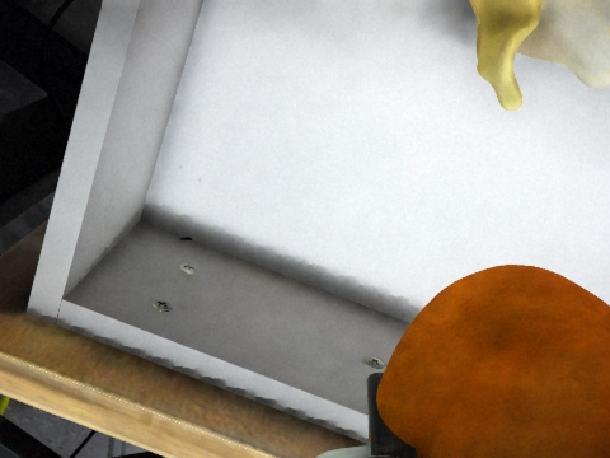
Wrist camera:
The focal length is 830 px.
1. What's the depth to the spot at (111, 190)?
Close to 343 mm.
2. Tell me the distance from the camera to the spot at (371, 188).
The spot at (371, 188) sits about 397 mm away.
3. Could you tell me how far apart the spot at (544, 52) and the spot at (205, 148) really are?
About 165 mm.
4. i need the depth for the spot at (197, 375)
Roughly 335 mm.
